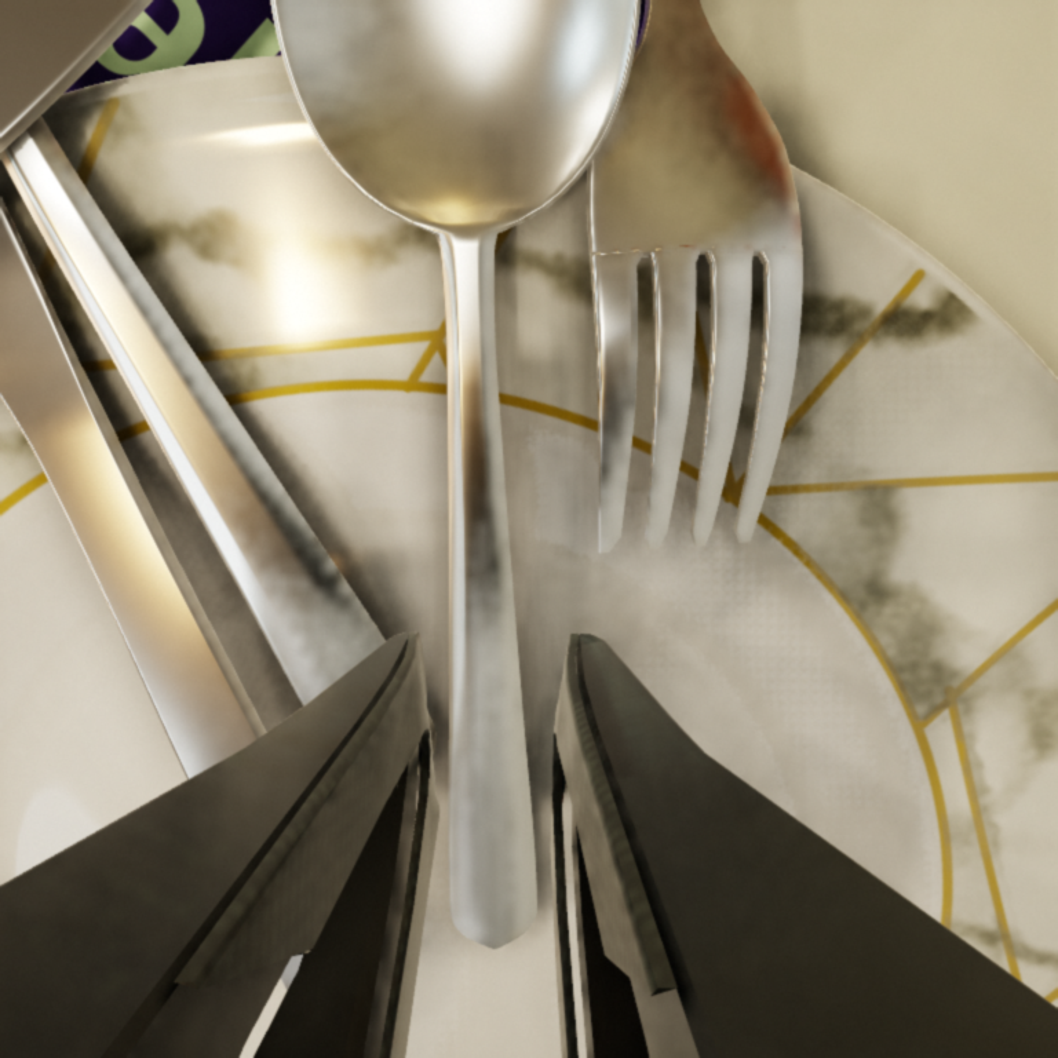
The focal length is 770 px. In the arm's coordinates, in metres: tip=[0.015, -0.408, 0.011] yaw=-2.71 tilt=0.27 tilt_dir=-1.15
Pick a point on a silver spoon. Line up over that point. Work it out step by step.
Silver spoon: pixel (407, 113)
Spot straight below the gripper: (494, 640)
Offset right in the image ≈ -0.010 m
Offset up in the image ≈ 0.066 m
Image right, in the arm's axes = (cos(yaw), sin(yaw)) = (cos(-2.71), sin(-2.71)) = (-0.908, -0.418)
Image up, in the arm's axes = (-sin(yaw), cos(yaw)) = (0.418, -0.908)
Move = offset right × image right + offset up × image up = -0.010 × (-0.908, -0.418) + 0.066 × (0.418, -0.908) = (0.037, -0.056) m
New position = tip + move = (0.015, -0.408) + (0.037, -0.056) = (0.052, -0.464) m
Distance to move = √(0.037² + (-0.056)²) = 0.067 m
Lined up before the move (within 0.02 m)? 0.067 ≥ 0.02, so no
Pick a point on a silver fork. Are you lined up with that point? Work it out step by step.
Silver fork: pixel (678, 204)
Spot straight below the gripper: (494, 640)
Offset right in the image ≈ 0.021 m
Offset up in the image ≈ 0.055 m
Image right, in the arm's axes = (cos(yaw), sin(yaw)) = (cos(-2.71), sin(-2.71)) = (-0.908, -0.418)
Image up, in the arm's axes = (-sin(yaw), cos(yaw)) = (0.418, -0.908)
Move = offset right × image right + offset up × image up = 0.021 × (-0.908, -0.418) + 0.055 × (0.418, -0.908) = (0.004, -0.059) m
New position = tip + move = (0.015, -0.408) + (0.004, -0.059) = (0.019, -0.467) m
Distance to move = √(0.004² + (-0.059)²) = 0.059 m
Lined up (within 0.02 m)? 0.059 ≥ 0.02, so no
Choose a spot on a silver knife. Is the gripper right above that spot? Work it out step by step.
Silver knife: pixel (29, 350)
Spot straight below the gripper: (494, 640)
Offset right in the image ≈ -0.059 m
Offset up in the image ≈ 0.040 m
Image right, in the arm's axes = (cos(yaw), sin(yaw)) = (cos(-2.71), sin(-2.71)) = (-0.908, -0.418)
Image up, in the arm's axes = (-sin(yaw), cos(yaw)) = (0.418, -0.908)
Move = offset right × image right + offset up × image up = -0.059 × (-0.908, -0.418) + 0.040 × (0.418, -0.908) = (0.070, -0.012) m
New position = tip + move = (0.015, -0.408) + (0.070, -0.012) = (0.085, -0.420) m
Distance to move = √(0.070² + (-0.012)²) = 0.071 m
Lined up (within 0.02 m)? 0.071 ≥ 0.02, so no
